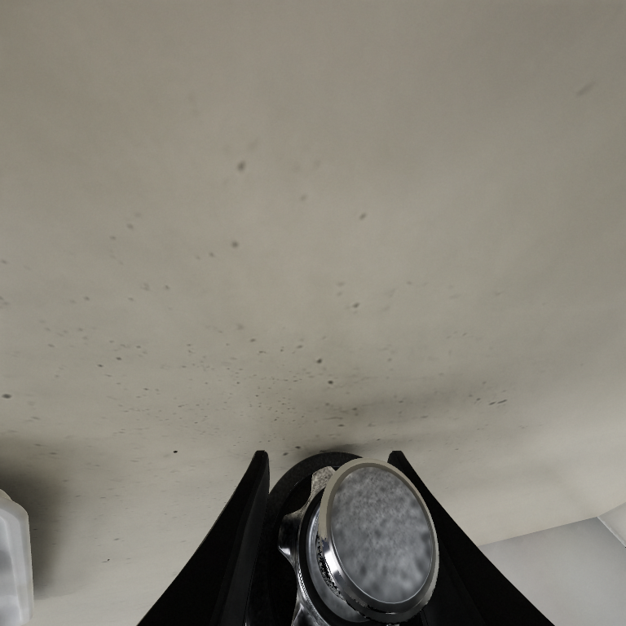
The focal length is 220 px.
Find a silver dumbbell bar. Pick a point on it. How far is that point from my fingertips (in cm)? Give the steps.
Where the fingertips would meet: pixel (327, 469), depth: about 10.5 cm
Silver dumbbell bar: pixel (365, 531), depth: about 4.3 cm
Forward = object depth - fingertip depth = 4.3 - 10.5 = -6.2 cm
Right of the fingertips: about 0.3 cm
Down from the fingertips: about -3.3 cm
Distance = sqrt(forward^2 + right^2 + down^2) = sqrt((-6.2)^2 + 0.3^2 + (-3.3)^2) = 7.0 cm
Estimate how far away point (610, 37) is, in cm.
5.8
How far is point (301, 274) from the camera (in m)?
0.08
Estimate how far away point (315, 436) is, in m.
0.14
